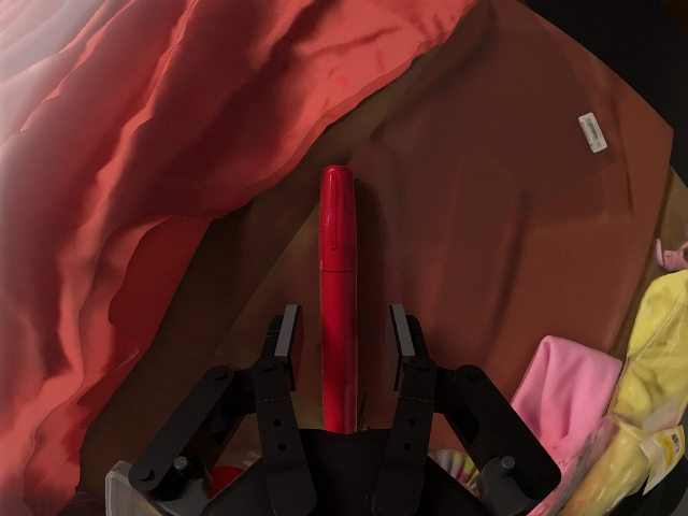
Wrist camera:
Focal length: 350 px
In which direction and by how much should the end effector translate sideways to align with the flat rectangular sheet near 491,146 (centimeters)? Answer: 8.4 to the right
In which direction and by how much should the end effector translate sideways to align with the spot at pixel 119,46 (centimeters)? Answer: 11.3 to the left
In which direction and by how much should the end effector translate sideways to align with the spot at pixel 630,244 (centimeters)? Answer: 19.8 to the right
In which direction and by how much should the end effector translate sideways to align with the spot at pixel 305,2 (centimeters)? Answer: 2.1 to the left
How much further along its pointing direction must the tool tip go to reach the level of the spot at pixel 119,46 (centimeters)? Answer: 3.4
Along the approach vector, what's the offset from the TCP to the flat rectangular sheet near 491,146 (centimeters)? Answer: 5.9
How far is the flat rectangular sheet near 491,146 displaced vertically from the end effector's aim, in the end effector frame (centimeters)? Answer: 7.7 up
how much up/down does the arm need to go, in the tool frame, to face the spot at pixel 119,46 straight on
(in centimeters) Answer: 14.0 up
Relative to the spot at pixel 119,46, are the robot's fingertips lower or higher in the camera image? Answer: lower
